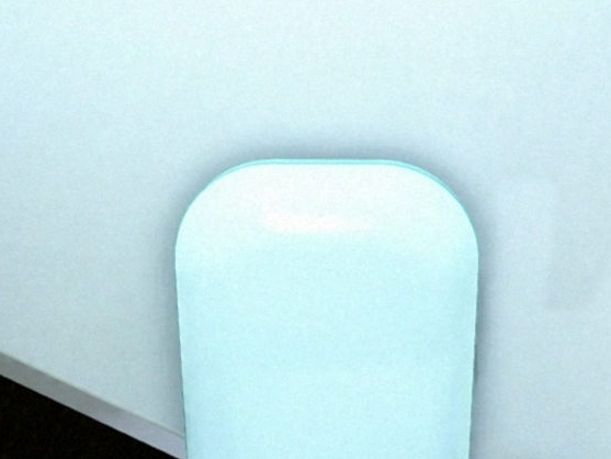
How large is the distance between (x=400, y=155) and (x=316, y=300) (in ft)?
0.101

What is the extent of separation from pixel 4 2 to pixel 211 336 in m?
0.061

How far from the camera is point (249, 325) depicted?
10.4 cm

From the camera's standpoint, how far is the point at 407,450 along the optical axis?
106mm

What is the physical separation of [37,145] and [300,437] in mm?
63

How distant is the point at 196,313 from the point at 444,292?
35mm

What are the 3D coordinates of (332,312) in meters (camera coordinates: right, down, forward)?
(0.004, 0.011, 0.102)

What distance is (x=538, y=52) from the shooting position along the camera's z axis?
11.4cm

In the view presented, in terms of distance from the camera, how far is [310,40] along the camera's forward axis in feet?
0.382

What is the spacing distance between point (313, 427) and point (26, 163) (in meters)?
0.063

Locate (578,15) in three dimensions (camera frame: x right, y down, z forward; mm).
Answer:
(42, -32, 113)

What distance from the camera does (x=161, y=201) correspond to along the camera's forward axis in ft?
0.406

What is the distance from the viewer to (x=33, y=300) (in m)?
0.129

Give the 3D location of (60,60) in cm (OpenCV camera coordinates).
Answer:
(-3.8, -2.6, 12.0)

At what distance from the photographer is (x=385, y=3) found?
0.114 m

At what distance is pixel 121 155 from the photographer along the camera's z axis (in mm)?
123

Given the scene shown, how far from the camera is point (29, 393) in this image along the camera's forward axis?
3.279 feet
